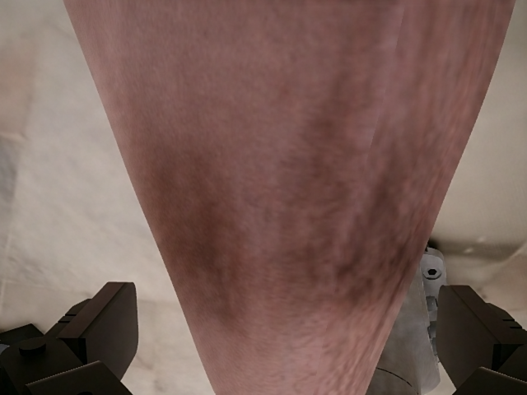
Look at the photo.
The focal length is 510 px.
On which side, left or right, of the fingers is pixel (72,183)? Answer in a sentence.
Measured against the claw, pixel (72,183) lies left.
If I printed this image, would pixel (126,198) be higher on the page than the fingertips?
Yes.
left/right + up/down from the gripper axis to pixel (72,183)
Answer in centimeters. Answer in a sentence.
In the gripper frame, pointing the fingers straight at pixel (72,183) calls for a shift of 21.3 cm left and 2.5 cm down.
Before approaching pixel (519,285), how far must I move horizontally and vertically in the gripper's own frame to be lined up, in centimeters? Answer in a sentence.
The sideways and vertical offset from the gripper's axis to pixel (519,285) is 23.9 cm right and 12.8 cm down.
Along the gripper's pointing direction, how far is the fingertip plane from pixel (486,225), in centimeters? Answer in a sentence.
Projected onto the approach axis, the distance from the fingertips to pixel (486,225) comes to 32.8 cm.
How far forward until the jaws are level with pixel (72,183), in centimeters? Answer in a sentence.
Ignoring sideways offset, pixel (72,183) is ahead of the fingertips along the approach axis by 35.5 cm.
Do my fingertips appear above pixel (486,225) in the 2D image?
No.
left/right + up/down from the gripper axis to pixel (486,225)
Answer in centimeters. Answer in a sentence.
To line the gripper up with pixel (486,225) in its own frame, it should move 18.9 cm right and 5.8 cm down.
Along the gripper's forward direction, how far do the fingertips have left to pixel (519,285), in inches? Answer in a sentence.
Ignoring sideways offset, pixel (519,285) is ahead of the fingertips along the approach axis by 14.0 in.
